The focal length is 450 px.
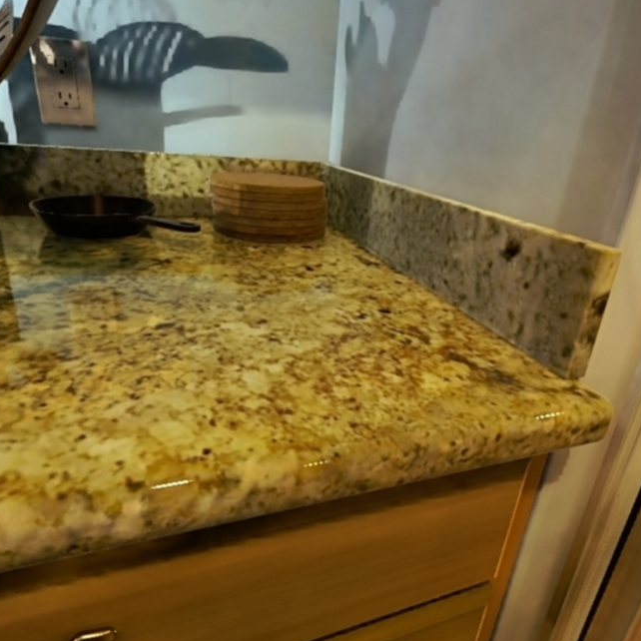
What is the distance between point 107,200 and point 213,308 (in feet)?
1.347

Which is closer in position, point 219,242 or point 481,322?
point 481,322

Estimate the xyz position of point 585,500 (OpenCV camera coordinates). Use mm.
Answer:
(242, 164, 404)

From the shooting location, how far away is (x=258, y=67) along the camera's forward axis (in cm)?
74.0

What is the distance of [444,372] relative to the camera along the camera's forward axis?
0.332 m

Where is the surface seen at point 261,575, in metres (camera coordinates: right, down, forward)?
(-0.037, 0.159, 0.287)

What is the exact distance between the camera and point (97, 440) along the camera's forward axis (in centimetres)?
24.2

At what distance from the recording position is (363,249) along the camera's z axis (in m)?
0.662

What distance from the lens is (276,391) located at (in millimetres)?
294

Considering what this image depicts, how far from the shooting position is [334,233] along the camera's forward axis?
2.457 feet

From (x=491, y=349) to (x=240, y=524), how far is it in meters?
0.237

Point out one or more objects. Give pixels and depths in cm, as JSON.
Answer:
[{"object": "black skillet", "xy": [124, 218], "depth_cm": 59.7}, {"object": "round brown mat", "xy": [284, 207], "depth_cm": 63.3}]

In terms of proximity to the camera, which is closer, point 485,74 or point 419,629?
point 419,629

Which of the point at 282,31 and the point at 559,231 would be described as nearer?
the point at 559,231

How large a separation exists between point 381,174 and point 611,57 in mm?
358

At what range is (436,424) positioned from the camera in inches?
10.69

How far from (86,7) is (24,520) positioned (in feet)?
2.362

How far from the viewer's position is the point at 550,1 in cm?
34.0
